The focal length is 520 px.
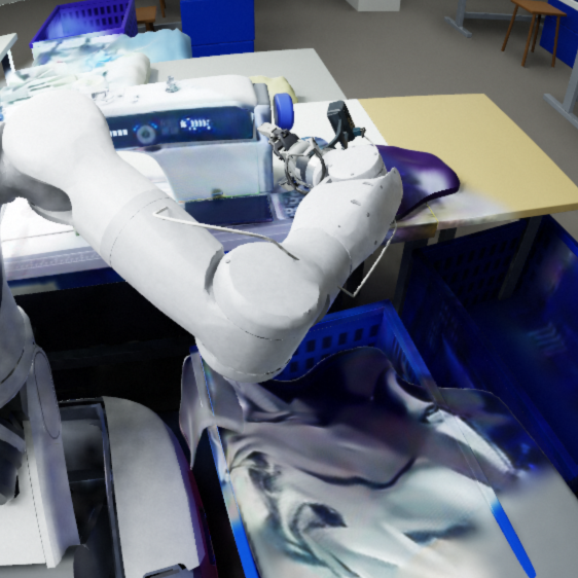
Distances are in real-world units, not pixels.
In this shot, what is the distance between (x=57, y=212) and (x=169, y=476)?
2.195 ft

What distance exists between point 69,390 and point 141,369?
0.790 feet

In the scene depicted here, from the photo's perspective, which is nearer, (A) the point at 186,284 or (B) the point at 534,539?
(A) the point at 186,284

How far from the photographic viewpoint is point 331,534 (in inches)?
29.84

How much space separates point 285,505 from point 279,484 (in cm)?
3.6

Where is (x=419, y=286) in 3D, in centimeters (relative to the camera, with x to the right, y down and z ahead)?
(29.4, -0.4, 116.0)

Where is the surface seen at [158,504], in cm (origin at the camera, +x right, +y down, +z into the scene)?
(-25.9, 43.2, 96.3)

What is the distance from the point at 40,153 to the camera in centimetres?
46.7

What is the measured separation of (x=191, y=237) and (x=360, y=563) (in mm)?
552

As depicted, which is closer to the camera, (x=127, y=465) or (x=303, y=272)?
(x=303, y=272)

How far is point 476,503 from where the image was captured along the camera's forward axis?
0.739m

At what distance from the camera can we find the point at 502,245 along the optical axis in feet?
4.043

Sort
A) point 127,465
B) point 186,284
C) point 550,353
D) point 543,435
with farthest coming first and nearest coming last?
1. point 550,353
2. point 127,465
3. point 543,435
4. point 186,284

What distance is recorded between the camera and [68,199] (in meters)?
0.527

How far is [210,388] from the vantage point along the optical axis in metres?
0.922

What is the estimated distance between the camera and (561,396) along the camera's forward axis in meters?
1.171

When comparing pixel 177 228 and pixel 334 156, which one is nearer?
pixel 177 228

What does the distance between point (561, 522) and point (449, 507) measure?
18.3 cm

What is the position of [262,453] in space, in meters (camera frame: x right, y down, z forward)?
(-0.044, 0.272, 0.837)

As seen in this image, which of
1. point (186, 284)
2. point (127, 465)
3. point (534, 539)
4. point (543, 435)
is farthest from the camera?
point (127, 465)

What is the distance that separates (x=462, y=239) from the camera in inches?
45.43

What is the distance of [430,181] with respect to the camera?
99.0 centimetres

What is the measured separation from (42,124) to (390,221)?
432 millimetres
